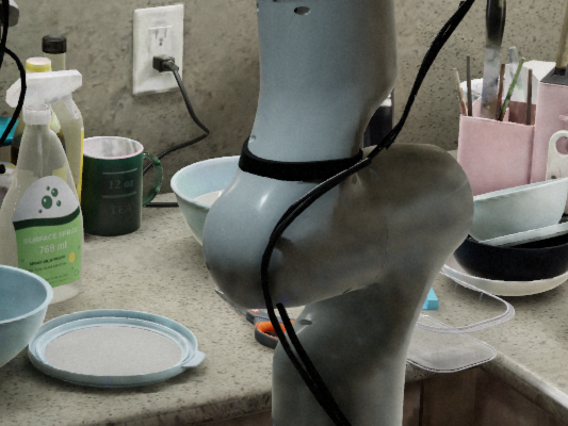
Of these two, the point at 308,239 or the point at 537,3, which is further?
the point at 537,3

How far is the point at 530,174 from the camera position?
277.9 centimetres

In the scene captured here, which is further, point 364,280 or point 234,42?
point 234,42

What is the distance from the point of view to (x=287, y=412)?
181.4cm

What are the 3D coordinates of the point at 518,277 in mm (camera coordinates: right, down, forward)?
(281, 77, 2628)

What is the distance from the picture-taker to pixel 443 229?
70.84 inches

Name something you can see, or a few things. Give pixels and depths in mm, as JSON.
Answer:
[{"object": "spray bottle", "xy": [45, 180], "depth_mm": 2546}, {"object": "lid", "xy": [151, 343], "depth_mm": 2491}, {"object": "white peeler", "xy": [557, 160], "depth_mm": 2733}, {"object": "green mug", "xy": [122, 190], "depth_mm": 2795}]

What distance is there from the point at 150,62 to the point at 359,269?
3.908ft

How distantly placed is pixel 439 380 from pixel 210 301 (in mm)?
289

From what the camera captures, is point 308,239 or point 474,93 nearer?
point 308,239

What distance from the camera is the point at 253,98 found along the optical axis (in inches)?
118.06

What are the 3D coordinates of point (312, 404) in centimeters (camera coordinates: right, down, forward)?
(2.4, 15.6, 179.5)

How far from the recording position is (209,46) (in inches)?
115.64

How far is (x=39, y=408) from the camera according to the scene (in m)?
2.326

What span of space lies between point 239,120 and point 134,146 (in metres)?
0.209

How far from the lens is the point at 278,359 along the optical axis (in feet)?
5.979

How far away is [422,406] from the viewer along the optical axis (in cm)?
256.6

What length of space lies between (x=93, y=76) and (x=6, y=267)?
17.94 inches
